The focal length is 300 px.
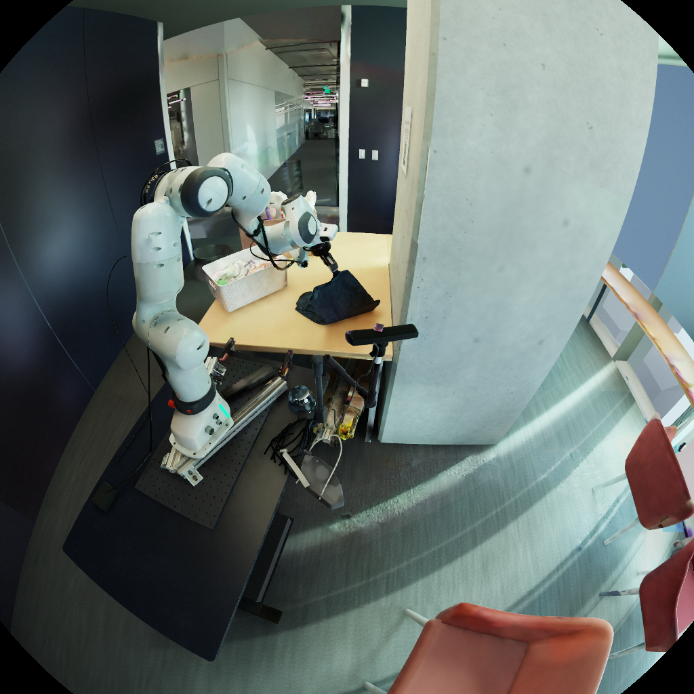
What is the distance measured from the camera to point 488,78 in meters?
0.512

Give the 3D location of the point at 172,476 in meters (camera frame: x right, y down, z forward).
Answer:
(-0.522, 0.389, 0.752)

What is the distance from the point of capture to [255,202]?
640mm

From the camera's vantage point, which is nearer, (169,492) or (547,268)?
(169,492)

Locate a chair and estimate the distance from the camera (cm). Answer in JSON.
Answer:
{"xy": [655, 464], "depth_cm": 85.9}

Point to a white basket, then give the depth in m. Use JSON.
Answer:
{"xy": [240, 291], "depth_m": 1.375}

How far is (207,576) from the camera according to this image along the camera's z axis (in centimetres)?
56.5

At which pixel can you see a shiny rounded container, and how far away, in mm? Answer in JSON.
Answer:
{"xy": [299, 396], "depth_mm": 941}

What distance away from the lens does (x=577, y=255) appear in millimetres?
820

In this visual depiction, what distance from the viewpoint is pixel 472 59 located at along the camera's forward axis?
0.481 meters

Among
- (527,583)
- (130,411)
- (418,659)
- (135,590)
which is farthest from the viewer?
(130,411)

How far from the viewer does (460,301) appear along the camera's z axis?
1.016 meters

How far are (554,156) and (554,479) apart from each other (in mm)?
1768

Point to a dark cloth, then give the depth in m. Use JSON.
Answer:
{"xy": [330, 298], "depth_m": 1.200}

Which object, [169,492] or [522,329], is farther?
[522,329]

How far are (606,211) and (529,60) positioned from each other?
548 mm

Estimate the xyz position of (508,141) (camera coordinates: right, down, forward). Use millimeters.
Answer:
(447, -569, 625)

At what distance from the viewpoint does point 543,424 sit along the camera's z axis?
1.775 metres

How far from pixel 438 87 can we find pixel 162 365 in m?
1.285

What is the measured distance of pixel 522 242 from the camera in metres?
0.833

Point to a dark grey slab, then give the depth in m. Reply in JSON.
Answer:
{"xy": [316, 471], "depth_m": 0.803}

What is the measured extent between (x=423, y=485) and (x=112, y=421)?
2133 millimetres
